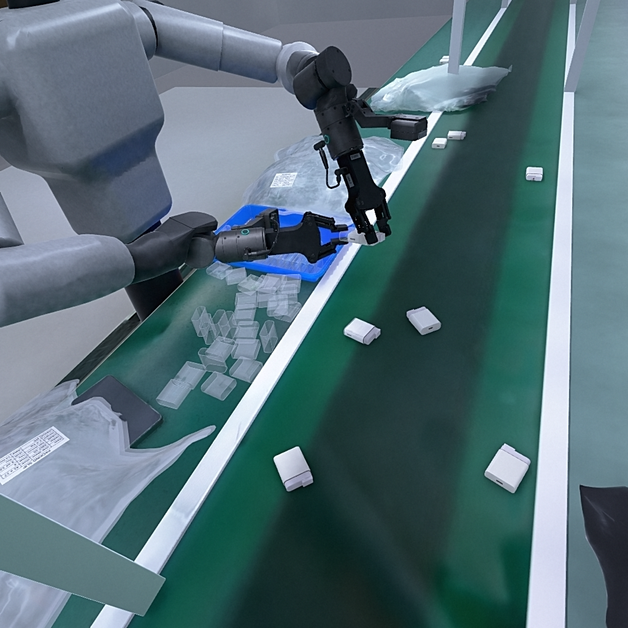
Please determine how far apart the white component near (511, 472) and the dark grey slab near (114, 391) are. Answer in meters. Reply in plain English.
Roughly 0.627 meters.

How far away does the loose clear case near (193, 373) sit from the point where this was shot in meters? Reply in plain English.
It's roughly 0.739 meters from the lens.

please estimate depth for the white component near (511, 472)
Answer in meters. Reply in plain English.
Looks like 0.557 meters.

